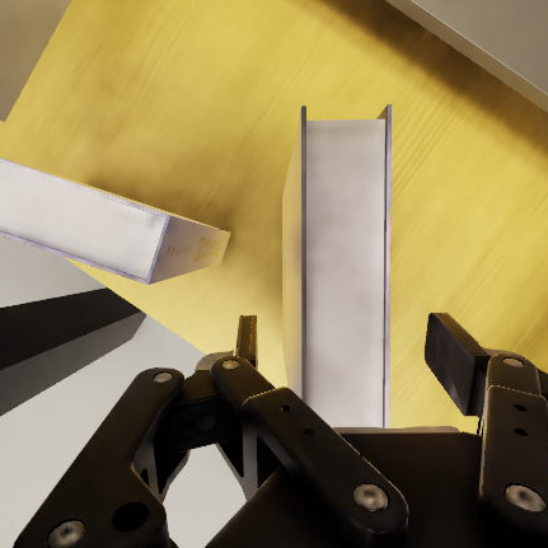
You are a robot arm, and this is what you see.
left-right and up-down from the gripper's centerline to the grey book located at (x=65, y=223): Left: 124 millimetres, then up: 38 millimetres
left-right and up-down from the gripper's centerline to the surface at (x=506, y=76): Right: 145 millimetres, then up: 120 millimetres
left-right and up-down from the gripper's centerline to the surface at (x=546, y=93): Right: 168 millimetres, then up: 107 millimetres
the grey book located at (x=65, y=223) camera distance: 190 millimetres
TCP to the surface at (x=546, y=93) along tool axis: 165 millimetres
